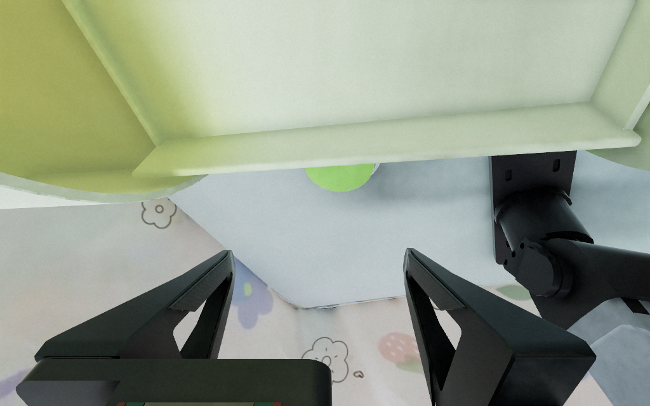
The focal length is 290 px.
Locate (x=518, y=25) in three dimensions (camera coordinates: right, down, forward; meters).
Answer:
(0.044, -0.040, 0.066)

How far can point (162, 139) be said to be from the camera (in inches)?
3.88

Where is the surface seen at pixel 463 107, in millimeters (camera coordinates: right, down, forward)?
(38, -26, 81)

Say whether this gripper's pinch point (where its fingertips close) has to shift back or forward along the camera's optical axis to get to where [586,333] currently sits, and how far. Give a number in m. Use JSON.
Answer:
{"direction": "forward", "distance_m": 0.046}

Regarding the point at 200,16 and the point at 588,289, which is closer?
the point at 200,16

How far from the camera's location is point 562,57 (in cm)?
7.0

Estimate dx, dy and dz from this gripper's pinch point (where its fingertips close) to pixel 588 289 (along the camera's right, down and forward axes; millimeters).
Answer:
(183, 29, 50)

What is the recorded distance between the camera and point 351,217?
0.38 metres

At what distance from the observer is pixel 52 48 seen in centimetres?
8.4

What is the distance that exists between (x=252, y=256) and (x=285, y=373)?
16.42 inches

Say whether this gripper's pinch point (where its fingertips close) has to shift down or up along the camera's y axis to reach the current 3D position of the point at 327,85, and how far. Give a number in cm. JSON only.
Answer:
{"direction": "up", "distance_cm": 6.3}

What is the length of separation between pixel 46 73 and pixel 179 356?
99mm

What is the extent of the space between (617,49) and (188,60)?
105 millimetres

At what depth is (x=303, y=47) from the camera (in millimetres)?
75

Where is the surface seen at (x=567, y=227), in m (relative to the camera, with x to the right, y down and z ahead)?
(0.214, 0.022, 0.258)

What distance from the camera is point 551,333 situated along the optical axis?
76mm

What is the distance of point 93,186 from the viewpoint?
9.7 cm

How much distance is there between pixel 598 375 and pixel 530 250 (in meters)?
0.09

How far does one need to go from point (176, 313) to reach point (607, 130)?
0.13 meters

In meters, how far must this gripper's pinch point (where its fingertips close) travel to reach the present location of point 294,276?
0.36

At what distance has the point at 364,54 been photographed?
7.4 cm

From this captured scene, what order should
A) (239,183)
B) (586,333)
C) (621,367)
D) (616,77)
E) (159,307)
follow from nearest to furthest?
(616,77)
(159,307)
(621,367)
(586,333)
(239,183)

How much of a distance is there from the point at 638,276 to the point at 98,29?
311mm

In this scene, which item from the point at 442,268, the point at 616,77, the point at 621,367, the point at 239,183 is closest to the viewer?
the point at 616,77

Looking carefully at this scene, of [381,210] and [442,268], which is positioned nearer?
[442,268]

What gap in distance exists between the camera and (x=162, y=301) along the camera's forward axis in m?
0.09

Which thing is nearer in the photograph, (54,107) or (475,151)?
(475,151)
